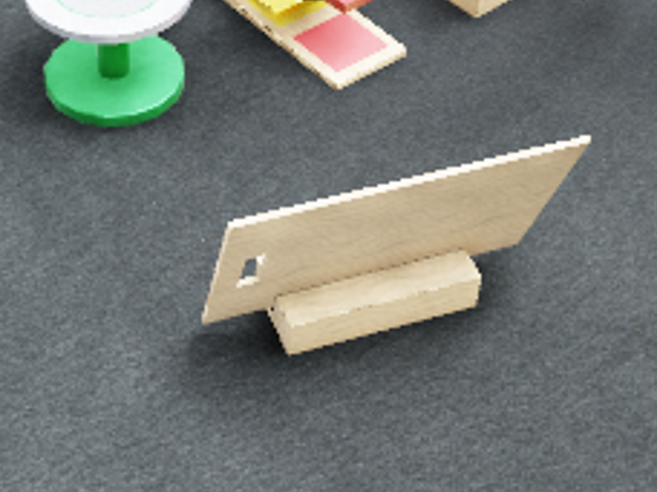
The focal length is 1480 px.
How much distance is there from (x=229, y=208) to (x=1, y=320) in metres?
0.18

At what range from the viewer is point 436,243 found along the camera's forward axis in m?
0.94

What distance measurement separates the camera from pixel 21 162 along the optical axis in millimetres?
1045

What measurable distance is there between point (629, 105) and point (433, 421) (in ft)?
1.12

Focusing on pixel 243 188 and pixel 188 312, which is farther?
pixel 243 188

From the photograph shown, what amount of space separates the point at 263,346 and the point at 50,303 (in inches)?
5.64

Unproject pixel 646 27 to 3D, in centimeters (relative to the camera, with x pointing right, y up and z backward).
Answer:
(24.9, 17.2, -118.8)

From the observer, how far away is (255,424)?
0.90 metres

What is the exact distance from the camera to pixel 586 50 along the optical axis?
1164 millimetres

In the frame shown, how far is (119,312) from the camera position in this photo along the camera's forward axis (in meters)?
0.95

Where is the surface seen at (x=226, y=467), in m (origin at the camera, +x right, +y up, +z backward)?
(-0.061, -0.132, -0.876)

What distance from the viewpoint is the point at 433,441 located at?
898 mm

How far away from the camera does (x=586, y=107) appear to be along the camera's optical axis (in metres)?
1.12

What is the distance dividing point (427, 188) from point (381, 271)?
0.369ft

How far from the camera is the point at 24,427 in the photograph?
88.6 cm

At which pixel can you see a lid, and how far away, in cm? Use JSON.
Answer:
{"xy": [505, 191], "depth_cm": 89.9}
